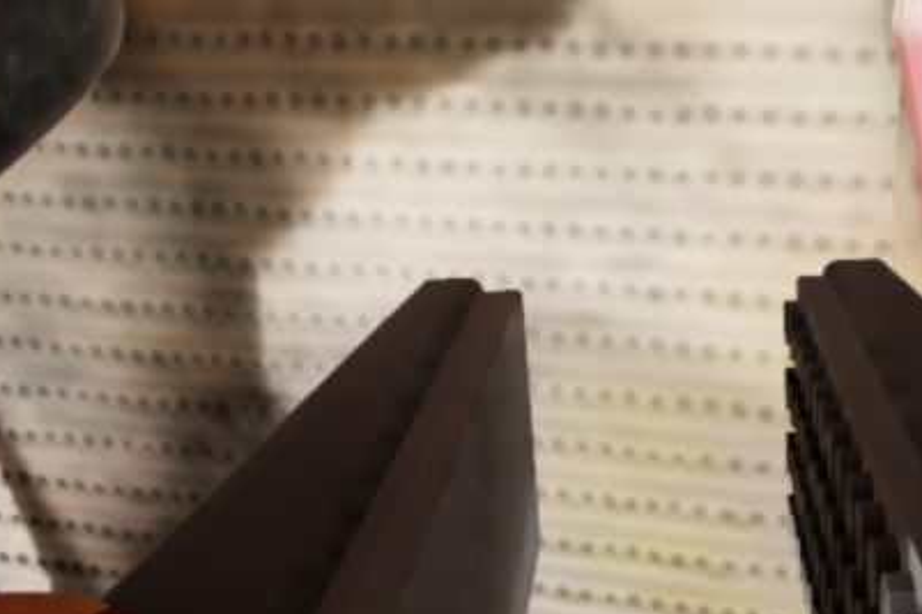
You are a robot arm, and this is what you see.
- Point (148,431) — how much sideways and how much up or down to line up?
A) right: 3.5 inches / up: 1.9 inches B) right: 3.5 inches / down: 1.9 inches C) left: 3.5 inches / up: 1.9 inches D) left: 3.5 inches / down: 1.9 inches
- D
- Point (711,187) — how much sideways and how much up or down to line up?
- right: 0.3 inches / up: 0.0 inches
- How far should I advance the hand so its fingertips are level with point (148,431)?
A) 12.5 inches B) 5.9 inches
- B
